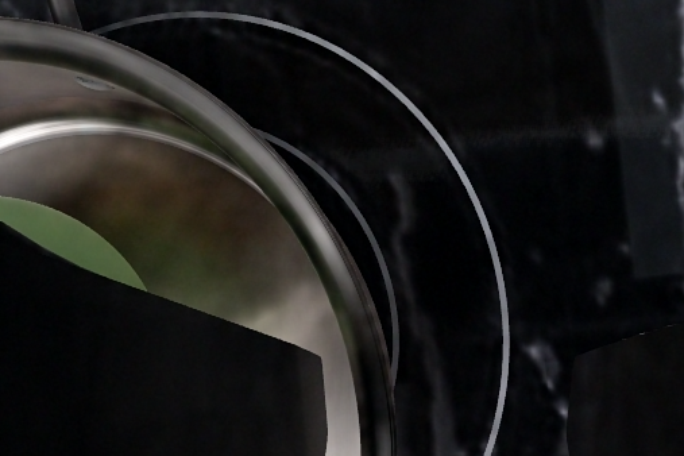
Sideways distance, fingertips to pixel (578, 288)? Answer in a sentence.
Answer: Centering the tool tip on pixel (578, 288) calls for a sideways translation of 0.7in right.
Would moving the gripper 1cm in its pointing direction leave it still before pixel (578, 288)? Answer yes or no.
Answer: yes
